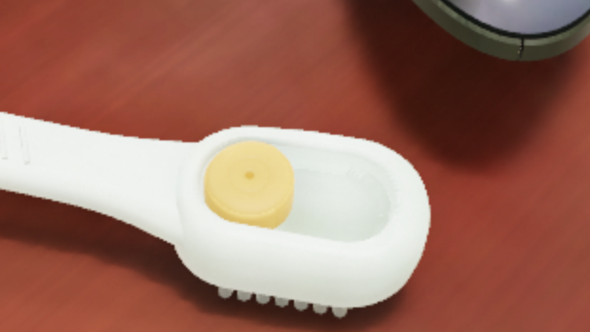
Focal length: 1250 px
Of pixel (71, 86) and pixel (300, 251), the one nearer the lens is pixel (300, 251).
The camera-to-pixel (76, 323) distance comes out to 33.9 cm.
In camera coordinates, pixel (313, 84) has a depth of 40.0 cm.
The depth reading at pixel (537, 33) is 33.2 cm.
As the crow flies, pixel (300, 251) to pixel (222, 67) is 10.3 cm.
